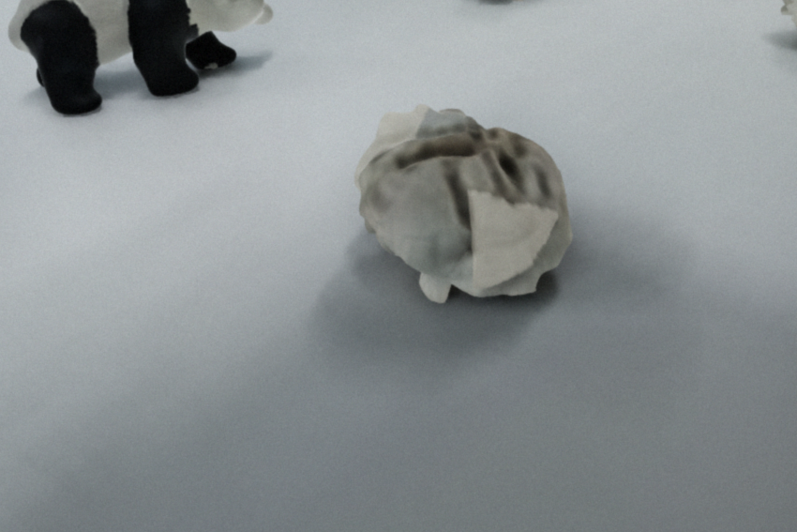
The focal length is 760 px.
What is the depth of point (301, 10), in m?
0.34
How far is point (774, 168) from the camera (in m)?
0.18
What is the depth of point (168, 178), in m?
0.20
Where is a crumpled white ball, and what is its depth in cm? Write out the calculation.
Position in the image: (422, 179)
Edge pixels: (359, 211), (565, 189)
Apparent size = sqrt((565 - 359)**2 + (211 - 189)**2) = 207 px
Real size ~ 4.0 cm
Depth = focal length * real size / apparent size = 760 * 4.0 / 207 = 14.7 cm
